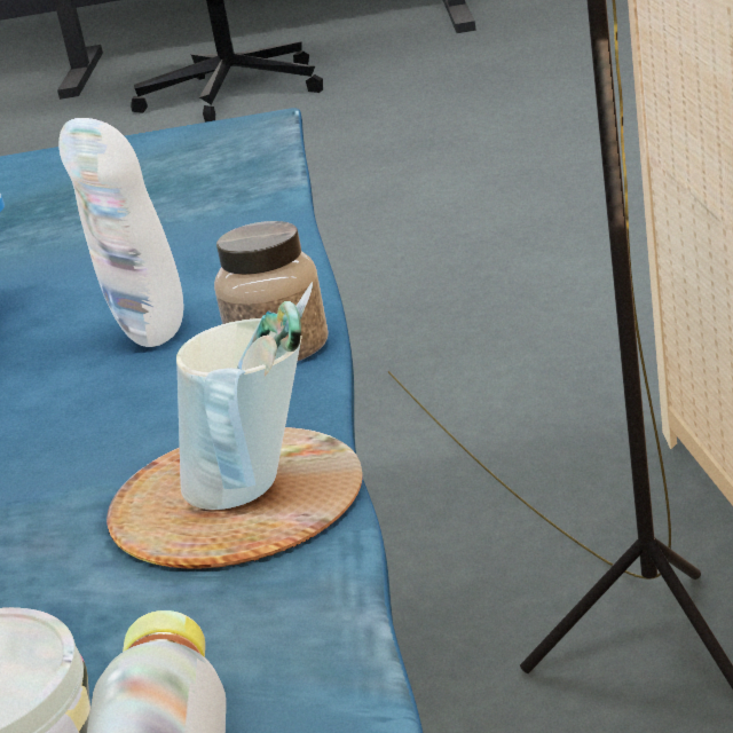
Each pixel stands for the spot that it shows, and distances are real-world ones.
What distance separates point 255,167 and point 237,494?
0.727 m

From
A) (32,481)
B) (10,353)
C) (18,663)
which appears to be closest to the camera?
(18,663)

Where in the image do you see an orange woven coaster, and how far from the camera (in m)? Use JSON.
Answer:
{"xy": [154, 512], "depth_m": 0.927}

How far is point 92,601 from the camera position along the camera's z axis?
858 millimetres

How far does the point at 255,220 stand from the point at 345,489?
55.5cm

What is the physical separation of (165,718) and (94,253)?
562mm

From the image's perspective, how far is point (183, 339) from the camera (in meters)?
1.183

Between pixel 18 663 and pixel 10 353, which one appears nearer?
pixel 18 663

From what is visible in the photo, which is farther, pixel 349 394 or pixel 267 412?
pixel 349 394

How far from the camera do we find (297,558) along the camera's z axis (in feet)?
2.836

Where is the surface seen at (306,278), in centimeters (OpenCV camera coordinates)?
(-4.5, -6.6, 109.1)

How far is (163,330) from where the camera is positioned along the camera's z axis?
117.3 cm

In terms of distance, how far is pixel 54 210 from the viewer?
5.082 ft

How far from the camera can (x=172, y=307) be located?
1.175 metres

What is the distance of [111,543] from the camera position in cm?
91.4

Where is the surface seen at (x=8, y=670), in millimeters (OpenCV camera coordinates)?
(-168, 143, 690)

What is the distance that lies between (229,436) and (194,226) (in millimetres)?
618

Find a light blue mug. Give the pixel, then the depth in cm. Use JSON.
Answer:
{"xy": [241, 422], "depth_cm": 87.7}

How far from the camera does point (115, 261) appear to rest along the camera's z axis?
114.0cm
